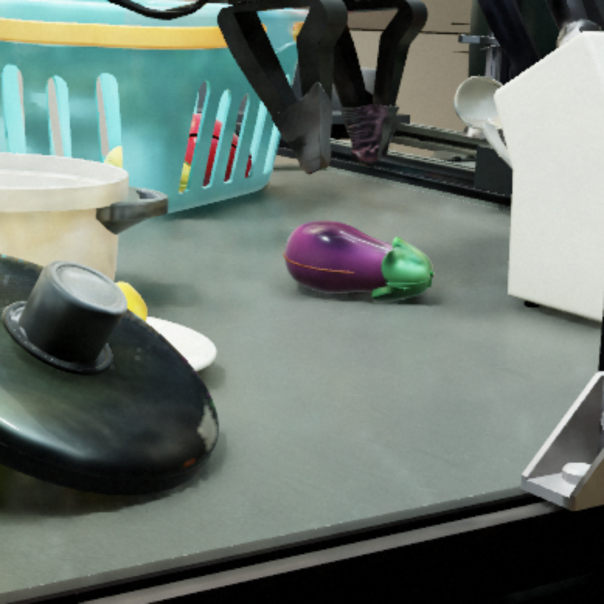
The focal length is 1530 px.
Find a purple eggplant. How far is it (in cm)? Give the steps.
Pixel: (347, 261)
Edge pixels: (285, 245), (432, 282)
Span in pixels = sqrt((432 - 285)^2 + (282 - 245)^2) = 152 px
Real span ≈ 7.2 cm
Depth = focal length * real span / span in pixels = 1530 * 7.2 / 152 = 72.5 cm
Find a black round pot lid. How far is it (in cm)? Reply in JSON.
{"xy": [126, 393], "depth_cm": 44.8}
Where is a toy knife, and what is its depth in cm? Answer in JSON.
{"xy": [499, 14], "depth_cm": 73.4}
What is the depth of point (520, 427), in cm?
52.5
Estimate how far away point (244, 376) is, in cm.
56.9
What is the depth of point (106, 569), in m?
0.378
